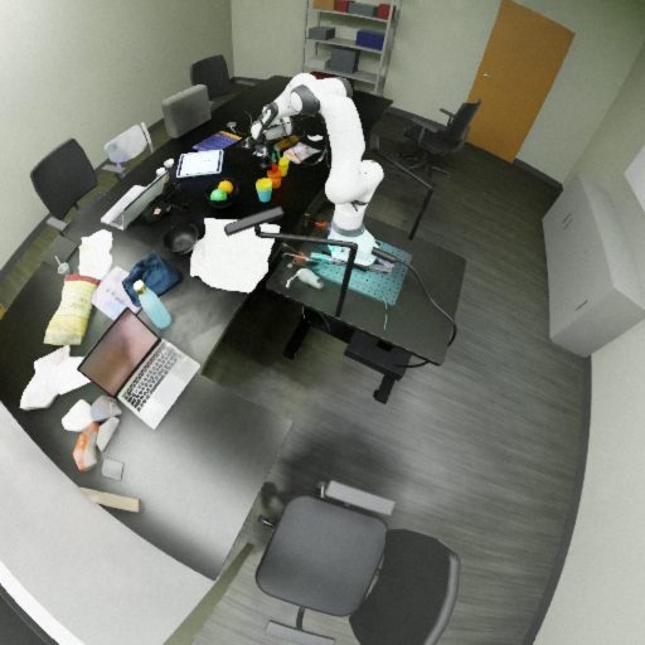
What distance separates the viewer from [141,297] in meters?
0.963

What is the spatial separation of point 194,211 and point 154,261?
43.4 centimetres

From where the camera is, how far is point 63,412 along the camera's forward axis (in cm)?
92.8

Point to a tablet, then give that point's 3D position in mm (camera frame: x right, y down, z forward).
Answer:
(203, 160), at (-684, -931, 1579)

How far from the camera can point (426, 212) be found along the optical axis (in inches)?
104.79

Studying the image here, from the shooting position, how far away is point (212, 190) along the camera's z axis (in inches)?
57.49

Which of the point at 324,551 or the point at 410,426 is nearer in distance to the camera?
the point at 324,551

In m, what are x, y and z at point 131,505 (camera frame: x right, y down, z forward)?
(-0.633, 0.608, 0.800)

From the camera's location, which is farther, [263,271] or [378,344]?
[378,344]

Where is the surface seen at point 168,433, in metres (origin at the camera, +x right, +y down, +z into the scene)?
(-0.530, 0.383, 0.959)

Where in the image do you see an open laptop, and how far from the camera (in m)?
[142,386], 1.017 m

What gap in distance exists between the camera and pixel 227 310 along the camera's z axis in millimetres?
1202

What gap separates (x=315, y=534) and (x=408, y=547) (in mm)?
396

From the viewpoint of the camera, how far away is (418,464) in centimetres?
165.8

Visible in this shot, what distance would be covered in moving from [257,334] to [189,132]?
1519 mm

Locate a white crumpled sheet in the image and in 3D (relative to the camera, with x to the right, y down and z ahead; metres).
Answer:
(35, 391), at (-1.171, 0.280, 0.904)

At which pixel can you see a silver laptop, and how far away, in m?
[120, 211], 1.419 m

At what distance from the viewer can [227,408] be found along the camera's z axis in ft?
3.363

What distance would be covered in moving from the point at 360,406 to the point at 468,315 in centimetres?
106.6

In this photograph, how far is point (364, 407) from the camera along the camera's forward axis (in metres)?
1.801
